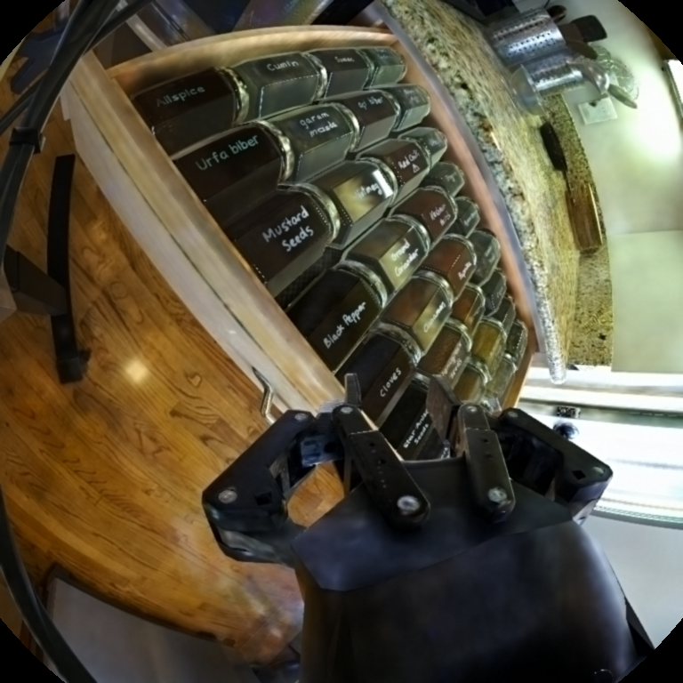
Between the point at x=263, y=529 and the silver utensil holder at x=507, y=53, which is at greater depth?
The silver utensil holder at x=507, y=53
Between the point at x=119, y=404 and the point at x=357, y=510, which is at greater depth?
The point at x=119, y=404
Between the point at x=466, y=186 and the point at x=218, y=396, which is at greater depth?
The point at x=218, y=396
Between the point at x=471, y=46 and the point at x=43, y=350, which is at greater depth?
The point at x=43, y=350
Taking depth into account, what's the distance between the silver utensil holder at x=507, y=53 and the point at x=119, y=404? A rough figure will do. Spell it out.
One hundred forty-five centimetres
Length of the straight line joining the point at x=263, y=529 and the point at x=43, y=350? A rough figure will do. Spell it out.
One hundred four centimetres
